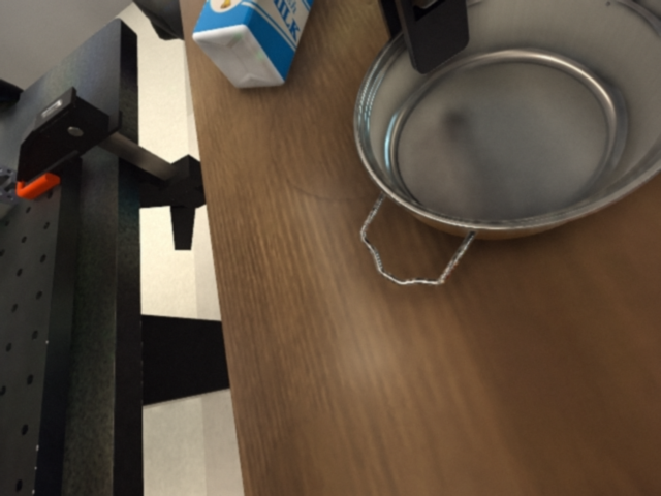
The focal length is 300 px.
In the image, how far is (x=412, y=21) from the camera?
0.105m

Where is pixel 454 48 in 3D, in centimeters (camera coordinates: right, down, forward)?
(4.8, -7.7, 11.7)

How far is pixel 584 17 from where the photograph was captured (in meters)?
0.108

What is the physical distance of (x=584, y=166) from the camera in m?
0.111

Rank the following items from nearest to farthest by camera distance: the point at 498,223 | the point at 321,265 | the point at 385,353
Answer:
1. the point at 498,223
2. the point at 385,353
3. the point at 321,265

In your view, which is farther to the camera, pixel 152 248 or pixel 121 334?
pixel 152 248

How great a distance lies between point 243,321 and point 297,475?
68 mm

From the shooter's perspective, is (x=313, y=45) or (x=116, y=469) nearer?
(x=116, y=469)

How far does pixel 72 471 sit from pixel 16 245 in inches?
6.41

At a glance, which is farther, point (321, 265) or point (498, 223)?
point (321, 265)

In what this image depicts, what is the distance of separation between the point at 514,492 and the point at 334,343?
74mm

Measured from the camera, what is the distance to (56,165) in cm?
21.4

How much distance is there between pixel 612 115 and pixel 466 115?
0.050 meters

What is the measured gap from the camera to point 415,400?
0.367ft

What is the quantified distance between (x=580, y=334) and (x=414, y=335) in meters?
0.053

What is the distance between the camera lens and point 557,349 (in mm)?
100

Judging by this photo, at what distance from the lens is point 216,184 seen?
18.3 centimetres

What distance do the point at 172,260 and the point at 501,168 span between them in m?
1.302

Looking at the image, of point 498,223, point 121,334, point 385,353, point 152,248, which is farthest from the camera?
point 152,248

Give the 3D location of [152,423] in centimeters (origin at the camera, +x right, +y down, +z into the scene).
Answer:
(-61.1, 60.0, 104.5)

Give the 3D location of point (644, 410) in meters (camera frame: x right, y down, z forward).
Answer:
(0.091, 0.047, 0.089)

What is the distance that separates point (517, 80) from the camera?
0.423ft

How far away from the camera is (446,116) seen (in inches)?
5.40
